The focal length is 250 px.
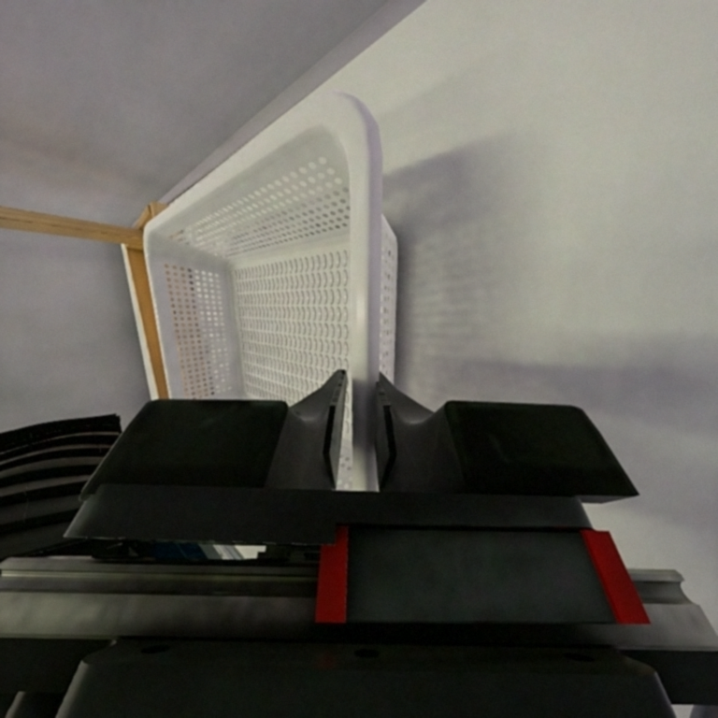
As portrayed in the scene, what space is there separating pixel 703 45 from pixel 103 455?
72.3 cm

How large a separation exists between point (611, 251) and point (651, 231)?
0.55 inches

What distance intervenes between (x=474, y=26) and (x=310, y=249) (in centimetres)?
17.7

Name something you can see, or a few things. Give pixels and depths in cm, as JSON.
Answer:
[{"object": "white plastic basket", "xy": [299, 317], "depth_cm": 28.0}]

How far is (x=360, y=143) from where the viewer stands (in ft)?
0.332

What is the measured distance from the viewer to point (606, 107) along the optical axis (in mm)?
118

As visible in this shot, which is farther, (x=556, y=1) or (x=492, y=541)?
(x=556, y=1)

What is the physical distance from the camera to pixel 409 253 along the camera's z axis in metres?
0.189

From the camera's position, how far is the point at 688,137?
105 mm

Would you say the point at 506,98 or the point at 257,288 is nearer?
the point at 506,98

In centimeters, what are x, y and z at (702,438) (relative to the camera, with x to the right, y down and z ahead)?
(16.1, 3.7, 11.6)

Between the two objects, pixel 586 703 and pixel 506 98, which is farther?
pixel 506 98

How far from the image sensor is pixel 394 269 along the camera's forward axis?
7.29 inches

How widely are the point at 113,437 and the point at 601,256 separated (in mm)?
710

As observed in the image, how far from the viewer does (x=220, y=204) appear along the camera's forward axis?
0.652 feet

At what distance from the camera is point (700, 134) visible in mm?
103

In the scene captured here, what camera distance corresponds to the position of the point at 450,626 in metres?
0.026

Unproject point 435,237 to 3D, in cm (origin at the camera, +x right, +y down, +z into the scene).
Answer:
(5.4, -8.6, 17.6)
